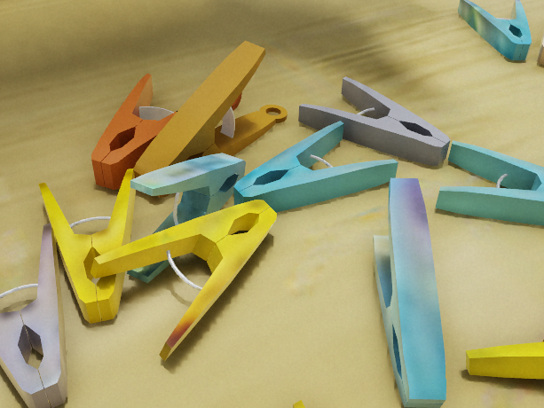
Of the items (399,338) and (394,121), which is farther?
(394,121)

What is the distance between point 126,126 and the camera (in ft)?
0.686

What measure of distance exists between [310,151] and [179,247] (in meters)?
0.064

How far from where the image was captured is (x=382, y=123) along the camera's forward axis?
0.722ft

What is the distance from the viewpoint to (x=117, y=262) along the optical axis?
0.515 feet

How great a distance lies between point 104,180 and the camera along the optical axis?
19.9cm

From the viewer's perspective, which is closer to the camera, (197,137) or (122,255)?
(122,255)

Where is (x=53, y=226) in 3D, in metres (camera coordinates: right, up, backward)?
(-0.063, -0.007, -0.175)

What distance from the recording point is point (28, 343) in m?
0.153

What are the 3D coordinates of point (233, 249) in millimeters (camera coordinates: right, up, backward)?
(-11, -12, -169)

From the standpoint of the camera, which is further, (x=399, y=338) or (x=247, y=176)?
(x=247, y=176)

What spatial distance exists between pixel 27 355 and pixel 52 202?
0.049 meters

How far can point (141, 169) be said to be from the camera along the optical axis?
0.195 m

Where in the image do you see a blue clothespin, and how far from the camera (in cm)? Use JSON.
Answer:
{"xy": [406, 271], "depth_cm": 15.2}

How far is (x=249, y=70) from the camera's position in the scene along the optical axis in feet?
0.667

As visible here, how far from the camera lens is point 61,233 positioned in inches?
6.79

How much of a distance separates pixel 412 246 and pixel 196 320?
0.189ft

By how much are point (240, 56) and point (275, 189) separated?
0.051 metres
